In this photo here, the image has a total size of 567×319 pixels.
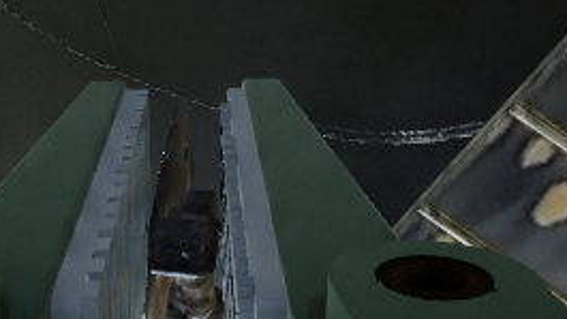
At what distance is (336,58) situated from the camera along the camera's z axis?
0.300m

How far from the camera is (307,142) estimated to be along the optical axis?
3.68 inches

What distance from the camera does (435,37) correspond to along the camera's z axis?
27.9 cm

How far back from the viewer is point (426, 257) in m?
0.052

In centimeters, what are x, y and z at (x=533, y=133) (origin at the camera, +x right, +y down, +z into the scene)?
(4.0, -0.4, 16.0)

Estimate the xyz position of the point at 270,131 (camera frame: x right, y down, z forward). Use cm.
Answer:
(-0.1, -0.3, 9.7)

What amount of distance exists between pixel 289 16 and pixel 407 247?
250 mm

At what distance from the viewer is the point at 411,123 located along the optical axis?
30.3cm

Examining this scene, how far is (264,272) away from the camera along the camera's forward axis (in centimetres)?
6.4

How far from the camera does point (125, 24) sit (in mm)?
335

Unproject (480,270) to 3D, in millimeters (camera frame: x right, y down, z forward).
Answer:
(10, 6, 51)

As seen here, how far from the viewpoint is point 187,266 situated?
0.383ft

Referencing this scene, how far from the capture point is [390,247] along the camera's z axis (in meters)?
0.054
